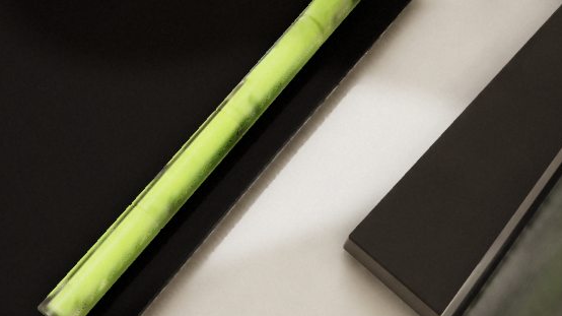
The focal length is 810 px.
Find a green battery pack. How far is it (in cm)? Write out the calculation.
Location: (234, 114)
Edges: (185, 143), (213, 168)
Apparent size = sqrt((213 - 185)^2 + (168 - 143)^2) = 38 px
Actual size ≈ 1.9 cm
Depth = focal length * actual size / apparent size = 810 * 1.9 / 38 = 40.5 cm
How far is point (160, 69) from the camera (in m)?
0.428
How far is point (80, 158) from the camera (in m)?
0.409
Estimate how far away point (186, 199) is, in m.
0.400
